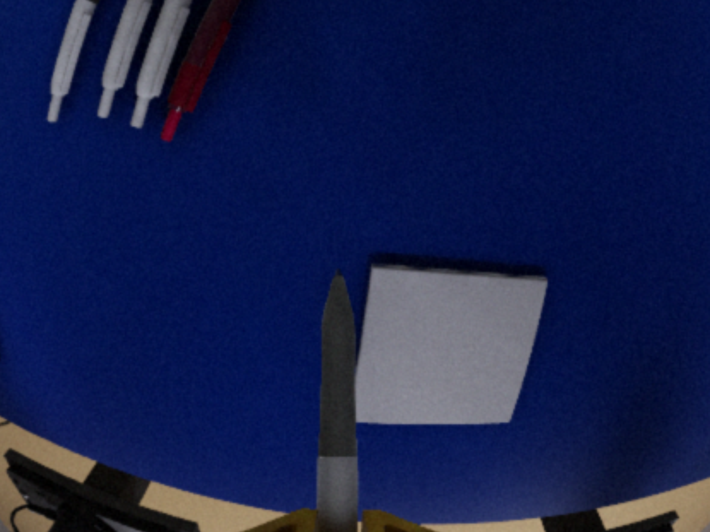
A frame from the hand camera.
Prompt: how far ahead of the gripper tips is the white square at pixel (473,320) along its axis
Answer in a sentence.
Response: The white square is 8.0 cm ahead.

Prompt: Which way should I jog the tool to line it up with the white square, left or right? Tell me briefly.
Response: Right, that's it.

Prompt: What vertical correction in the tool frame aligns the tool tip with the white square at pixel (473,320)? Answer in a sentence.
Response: Shift 1.8 cm up.

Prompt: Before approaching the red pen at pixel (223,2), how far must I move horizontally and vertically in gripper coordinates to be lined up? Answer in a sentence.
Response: The gripper should go 4.0 cm left and 14.0 cm up.

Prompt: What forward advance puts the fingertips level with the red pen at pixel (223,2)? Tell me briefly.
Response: 7.2 cm more.

